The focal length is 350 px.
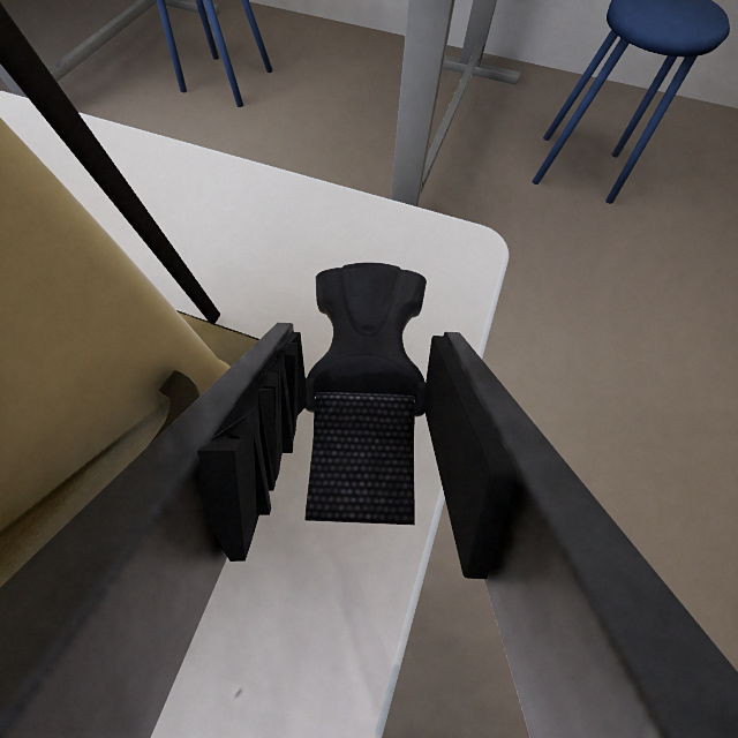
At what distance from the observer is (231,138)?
4.505 ft

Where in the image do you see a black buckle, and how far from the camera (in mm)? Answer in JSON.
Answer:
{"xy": [370, 322], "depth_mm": 92}

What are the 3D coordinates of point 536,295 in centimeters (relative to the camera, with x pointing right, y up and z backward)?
(52.7, 23.0, -110.3)

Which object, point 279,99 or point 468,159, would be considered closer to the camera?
point 468,159

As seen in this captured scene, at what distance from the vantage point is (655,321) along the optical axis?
3.522ft

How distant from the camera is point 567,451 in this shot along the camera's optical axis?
909mm

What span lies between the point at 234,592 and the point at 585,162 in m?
1.75

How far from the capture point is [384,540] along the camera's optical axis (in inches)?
6.66

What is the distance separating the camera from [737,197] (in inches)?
51.02

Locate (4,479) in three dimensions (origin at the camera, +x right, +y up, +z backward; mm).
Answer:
(-98, -30, -95)

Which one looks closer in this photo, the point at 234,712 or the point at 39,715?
the point at 39,715

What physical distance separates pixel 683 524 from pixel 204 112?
210.1 centimetres

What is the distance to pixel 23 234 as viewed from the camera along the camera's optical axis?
0.08 meters

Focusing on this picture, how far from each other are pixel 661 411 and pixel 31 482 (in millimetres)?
1242

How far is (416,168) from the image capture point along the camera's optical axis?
1013 millimetres

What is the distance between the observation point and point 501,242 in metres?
0.25

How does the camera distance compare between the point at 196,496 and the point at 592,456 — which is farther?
the point at 592,456

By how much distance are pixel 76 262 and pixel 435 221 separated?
8.51 inches
